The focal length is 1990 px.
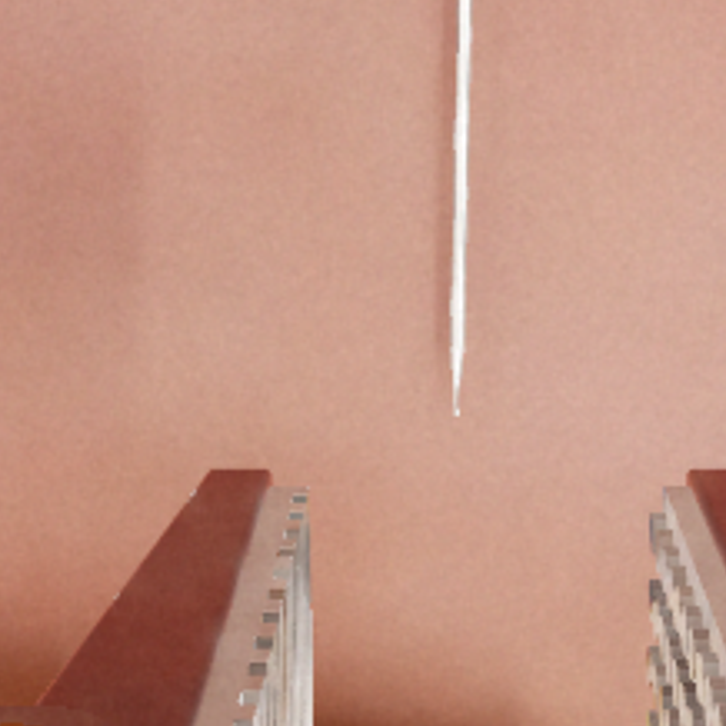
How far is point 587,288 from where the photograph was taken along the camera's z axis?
20.1 cm

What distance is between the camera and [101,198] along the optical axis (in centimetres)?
20.1

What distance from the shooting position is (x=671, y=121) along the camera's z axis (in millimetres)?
197

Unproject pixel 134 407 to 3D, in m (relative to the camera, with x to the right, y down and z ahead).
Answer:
(-0.023, 0.005, 0.206)

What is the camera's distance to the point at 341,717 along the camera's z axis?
0.21 meters

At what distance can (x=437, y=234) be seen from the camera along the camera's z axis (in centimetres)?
20.1

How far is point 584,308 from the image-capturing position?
7.95 inches

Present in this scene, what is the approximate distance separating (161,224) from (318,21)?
1.02 inches

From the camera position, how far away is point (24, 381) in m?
0.21

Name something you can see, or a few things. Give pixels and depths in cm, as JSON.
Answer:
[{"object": "thin white rod", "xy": [467, 8], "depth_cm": 19.3}]

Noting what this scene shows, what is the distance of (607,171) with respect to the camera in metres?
0.20

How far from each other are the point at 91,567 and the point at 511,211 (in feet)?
0.19

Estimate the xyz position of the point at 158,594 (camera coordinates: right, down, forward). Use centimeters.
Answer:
(-1.3, 1.4, 12.4)
